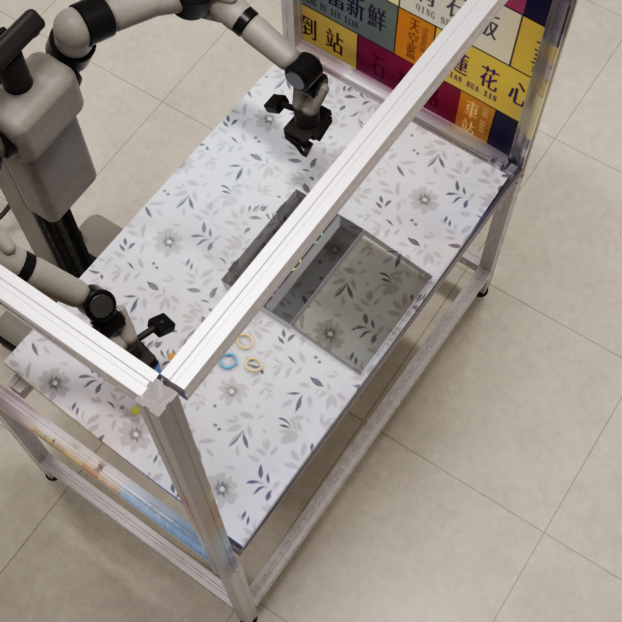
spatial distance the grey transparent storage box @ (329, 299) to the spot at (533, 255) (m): 1.15
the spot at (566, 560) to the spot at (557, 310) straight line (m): 0.77
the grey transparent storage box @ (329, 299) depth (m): 2.39
